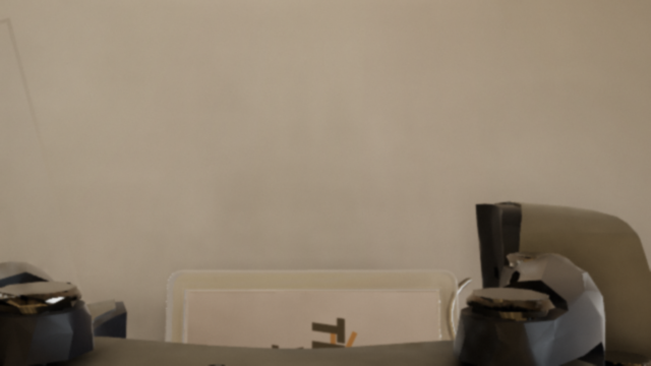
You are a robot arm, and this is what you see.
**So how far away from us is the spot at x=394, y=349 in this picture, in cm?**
7.4

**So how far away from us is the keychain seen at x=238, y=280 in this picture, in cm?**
16.0

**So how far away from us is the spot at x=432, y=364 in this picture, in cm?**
6.8

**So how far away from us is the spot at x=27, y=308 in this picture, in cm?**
6.5

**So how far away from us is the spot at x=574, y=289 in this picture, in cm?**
7.4

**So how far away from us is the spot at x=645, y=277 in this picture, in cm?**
10.2

